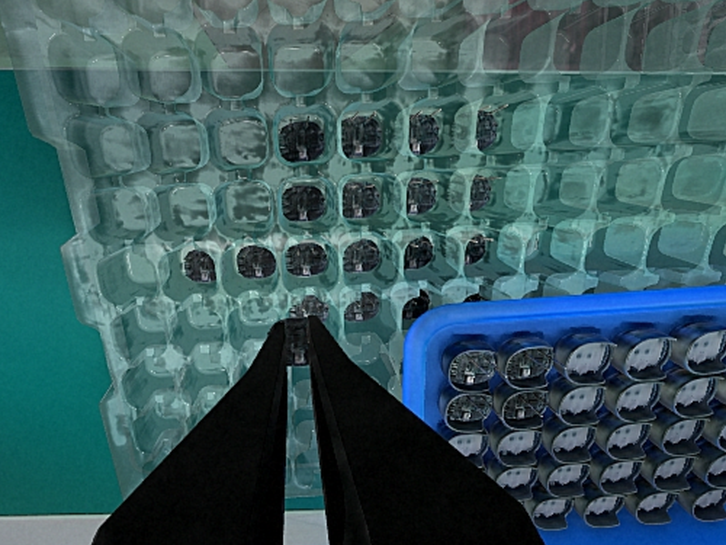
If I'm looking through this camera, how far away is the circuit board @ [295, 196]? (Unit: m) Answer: 0.170m
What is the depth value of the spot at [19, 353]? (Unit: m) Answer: 0.161m
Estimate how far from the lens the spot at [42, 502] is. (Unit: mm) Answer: 202mm
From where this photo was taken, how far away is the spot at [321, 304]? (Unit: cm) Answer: 19.7cm
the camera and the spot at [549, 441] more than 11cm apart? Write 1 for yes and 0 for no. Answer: 1
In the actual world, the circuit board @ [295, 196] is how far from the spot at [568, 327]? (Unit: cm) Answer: 16.0cm
